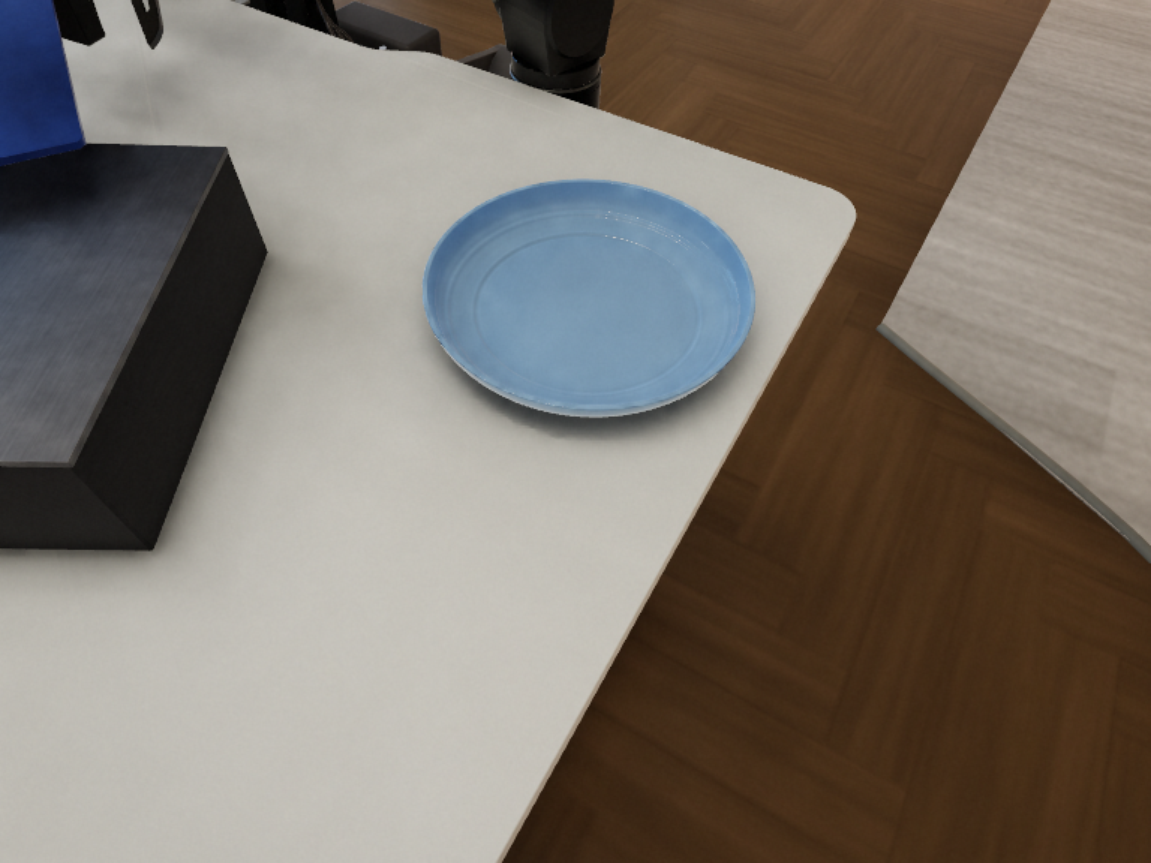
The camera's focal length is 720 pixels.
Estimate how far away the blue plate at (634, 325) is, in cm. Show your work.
True span ≈ 19.6 cm
Edges: (422, 297), (754, 297)
Apparent span = 754 - 422 = 332 px
Distance = focal length * true span / apparent span = 720 * 19.6 / 332 = 42.5 cm
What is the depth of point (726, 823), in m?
0.956
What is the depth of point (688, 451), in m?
0.387
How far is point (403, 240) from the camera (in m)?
0.482
